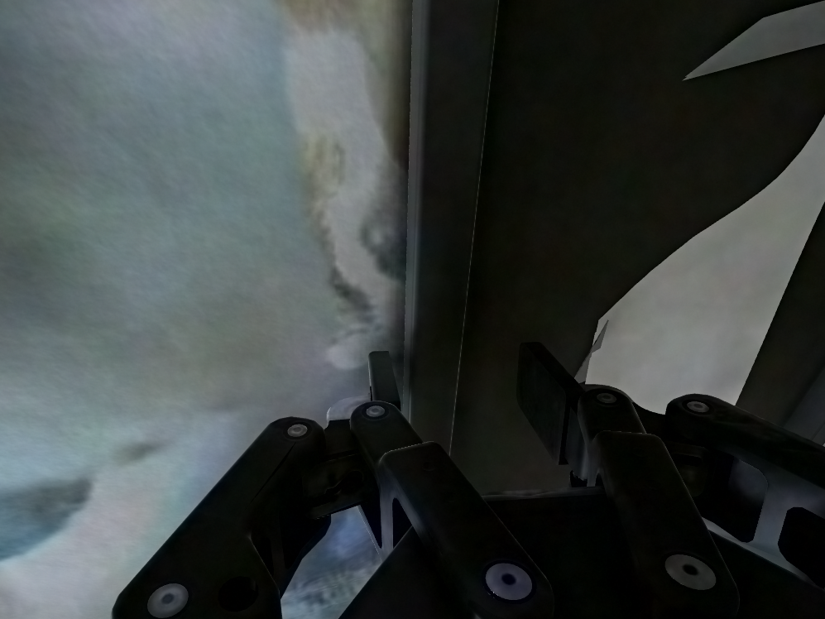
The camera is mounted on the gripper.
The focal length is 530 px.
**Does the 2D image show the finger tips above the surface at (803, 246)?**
No.

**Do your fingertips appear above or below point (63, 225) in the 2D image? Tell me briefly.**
The fingertips appear below point (63, 225) in the 2D image.

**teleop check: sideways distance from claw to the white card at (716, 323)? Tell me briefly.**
Close to 112 mm to the right.

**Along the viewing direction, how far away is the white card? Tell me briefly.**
It's about 209 mm away.

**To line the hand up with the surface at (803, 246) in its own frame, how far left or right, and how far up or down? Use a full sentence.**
Move the gripper 138 mm to the right and 34 mm up.

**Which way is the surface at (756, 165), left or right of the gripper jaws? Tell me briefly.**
My answer: right.

